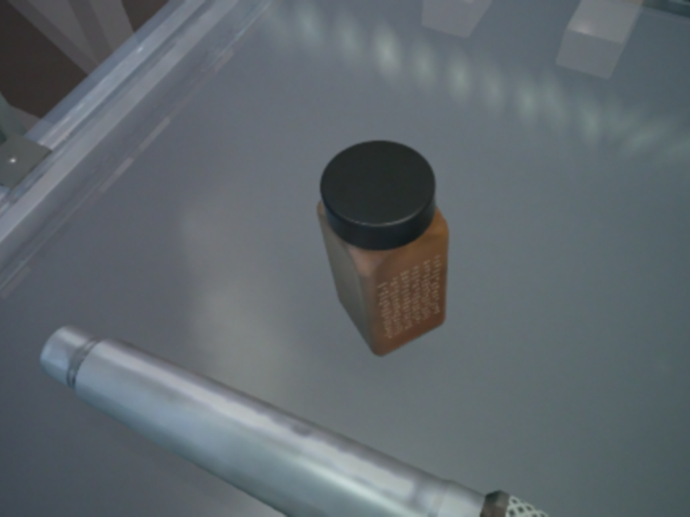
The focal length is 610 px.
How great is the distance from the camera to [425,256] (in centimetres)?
24.1

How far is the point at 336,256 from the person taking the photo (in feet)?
0.830

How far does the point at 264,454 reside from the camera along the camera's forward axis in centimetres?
23.2

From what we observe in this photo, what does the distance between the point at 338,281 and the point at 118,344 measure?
10.3 centimetres

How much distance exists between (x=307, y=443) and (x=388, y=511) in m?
0.039

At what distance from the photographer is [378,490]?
0.220 m

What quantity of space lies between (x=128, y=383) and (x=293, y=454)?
0.259 feet

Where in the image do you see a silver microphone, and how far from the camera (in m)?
[212, 424], 0.241 m

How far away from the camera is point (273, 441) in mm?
234

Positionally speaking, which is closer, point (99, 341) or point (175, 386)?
point (175, 386)

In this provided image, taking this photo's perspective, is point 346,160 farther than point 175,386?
No

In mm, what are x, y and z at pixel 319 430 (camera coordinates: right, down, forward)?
(-10, 68, 241)

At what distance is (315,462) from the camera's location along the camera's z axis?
0.748 ft

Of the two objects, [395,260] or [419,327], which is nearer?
[395,260]

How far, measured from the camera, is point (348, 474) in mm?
224

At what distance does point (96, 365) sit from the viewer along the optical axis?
0.860ft

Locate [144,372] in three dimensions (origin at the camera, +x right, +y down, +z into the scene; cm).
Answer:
(-8.5, 4.8, 25.8)

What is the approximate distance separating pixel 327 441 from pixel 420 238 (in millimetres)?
86
